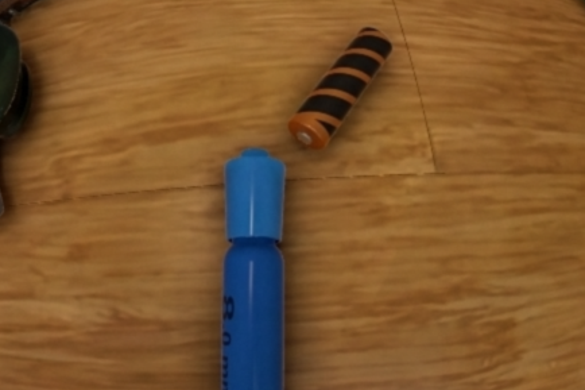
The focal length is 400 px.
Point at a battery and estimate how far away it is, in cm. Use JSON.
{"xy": [341, 89], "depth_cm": 12.1}
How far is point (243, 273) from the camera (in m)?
0.107
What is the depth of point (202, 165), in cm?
13.2
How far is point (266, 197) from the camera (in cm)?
11.1
